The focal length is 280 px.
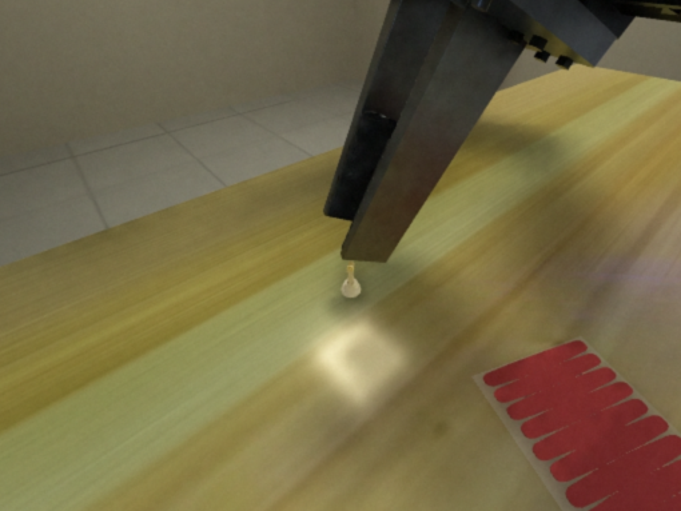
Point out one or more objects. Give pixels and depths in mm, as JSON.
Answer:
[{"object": "flat red sheet", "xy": [629, 495], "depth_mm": 95}]

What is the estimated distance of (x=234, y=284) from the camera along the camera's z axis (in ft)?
0.595

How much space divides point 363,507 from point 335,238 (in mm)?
154

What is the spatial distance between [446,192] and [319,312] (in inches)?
6.43

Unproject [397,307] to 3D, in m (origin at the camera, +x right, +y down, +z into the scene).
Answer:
(0.034, 0.032, 0.163)

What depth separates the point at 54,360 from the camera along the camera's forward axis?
0.492ft

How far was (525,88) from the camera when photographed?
461 millimetres

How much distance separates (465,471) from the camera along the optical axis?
10.5cm

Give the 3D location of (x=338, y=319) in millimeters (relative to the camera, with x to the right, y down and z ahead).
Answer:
(0, 38, 159)

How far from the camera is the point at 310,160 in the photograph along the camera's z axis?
29.9cm

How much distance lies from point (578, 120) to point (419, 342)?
16.16 inches

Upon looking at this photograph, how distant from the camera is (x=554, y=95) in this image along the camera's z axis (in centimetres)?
43.5

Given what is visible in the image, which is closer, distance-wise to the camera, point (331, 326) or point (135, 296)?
point (331, 326)

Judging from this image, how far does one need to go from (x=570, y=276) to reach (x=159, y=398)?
24.4 centimetres

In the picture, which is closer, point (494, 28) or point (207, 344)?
point (494, 28)

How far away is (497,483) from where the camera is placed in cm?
10.2

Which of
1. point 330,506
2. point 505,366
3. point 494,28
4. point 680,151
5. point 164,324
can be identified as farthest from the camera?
point 680,151

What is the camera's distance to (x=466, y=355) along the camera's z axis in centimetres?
14.0
